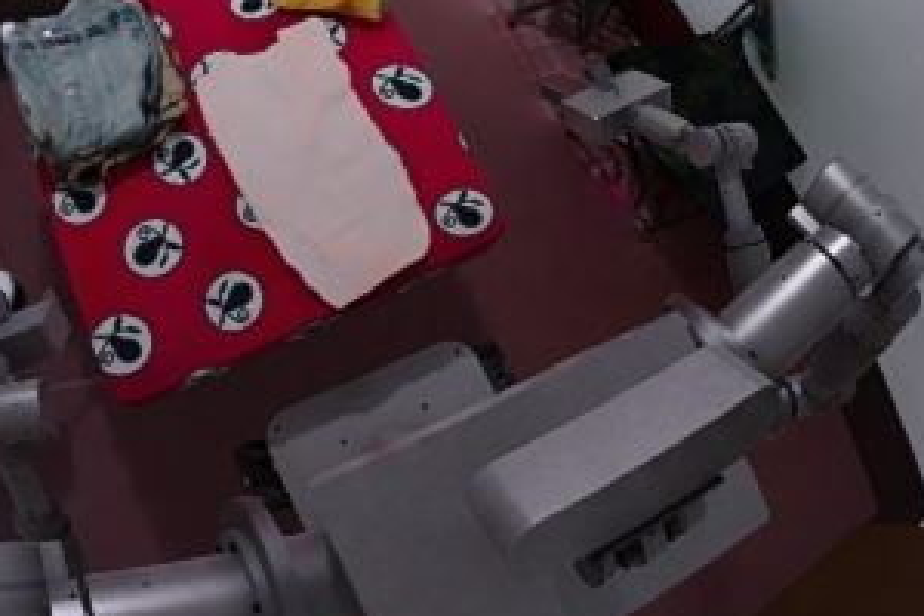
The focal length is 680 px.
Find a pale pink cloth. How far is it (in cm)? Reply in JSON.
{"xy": [324, 229], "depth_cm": 123.4}
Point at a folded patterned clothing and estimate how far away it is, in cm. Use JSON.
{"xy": [90, 167], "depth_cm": 118.6}
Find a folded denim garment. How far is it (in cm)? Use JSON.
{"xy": [90, 75], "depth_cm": 118.8}
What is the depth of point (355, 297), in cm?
120.0
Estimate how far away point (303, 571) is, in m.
0.458
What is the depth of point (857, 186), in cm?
53.0
